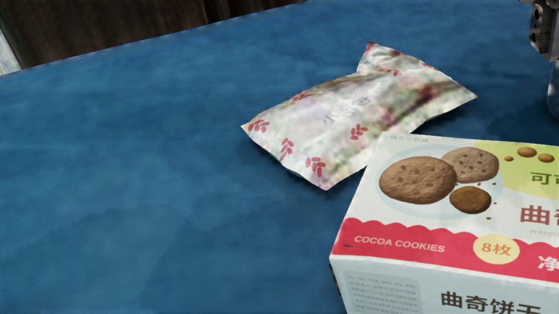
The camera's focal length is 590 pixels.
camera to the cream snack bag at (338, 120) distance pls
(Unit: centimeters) 40.3 centimetres
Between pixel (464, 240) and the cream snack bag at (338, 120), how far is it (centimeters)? 14.9 centimetres
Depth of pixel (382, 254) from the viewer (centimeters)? 27.8 centimetres
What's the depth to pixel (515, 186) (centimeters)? 30.0 centimetres
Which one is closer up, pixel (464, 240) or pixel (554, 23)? pixel (464, 240)
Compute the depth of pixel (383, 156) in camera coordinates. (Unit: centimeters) 33.2 centimetres
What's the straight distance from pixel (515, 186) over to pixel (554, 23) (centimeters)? 12.0 centimetres
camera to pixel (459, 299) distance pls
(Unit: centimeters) 27.6 centimetres
